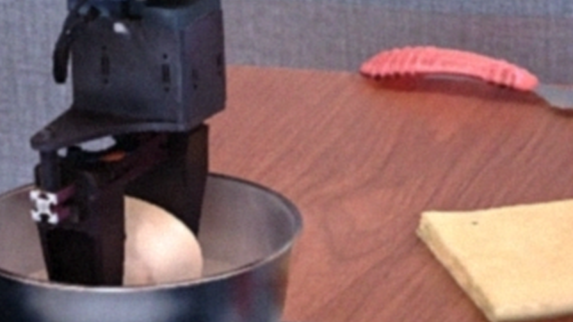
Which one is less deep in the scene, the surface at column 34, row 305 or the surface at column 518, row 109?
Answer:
Between the surface at column 34, row 305 and the surface at column 518, row 109, the one more in the foreground is the surface at column 34, row 305.
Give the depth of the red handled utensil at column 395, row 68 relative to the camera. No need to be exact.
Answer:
The red handled utensil at column 395, row 68 lies at roughly 2.0 metres from the camera.
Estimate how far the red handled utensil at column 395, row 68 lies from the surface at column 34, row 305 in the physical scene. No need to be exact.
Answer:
The actual distance between the surface at column 34, row 305 and the red handled utensil at column 395, row 68 is close to 0.5 metres.
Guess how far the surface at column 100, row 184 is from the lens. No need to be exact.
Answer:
From the viewpoint of this photo, the surface at column 100, row 184 is 1.6 metres away.
